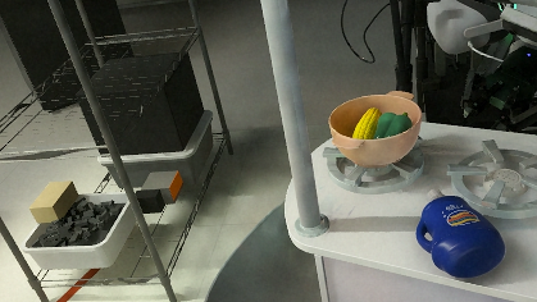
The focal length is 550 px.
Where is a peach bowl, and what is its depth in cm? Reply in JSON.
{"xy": [365, 152], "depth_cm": 68.1}
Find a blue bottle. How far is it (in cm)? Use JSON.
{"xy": [464, 248], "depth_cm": 54.8}
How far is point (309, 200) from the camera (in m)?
0.639
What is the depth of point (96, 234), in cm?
189.5
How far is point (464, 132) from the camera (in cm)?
80.0
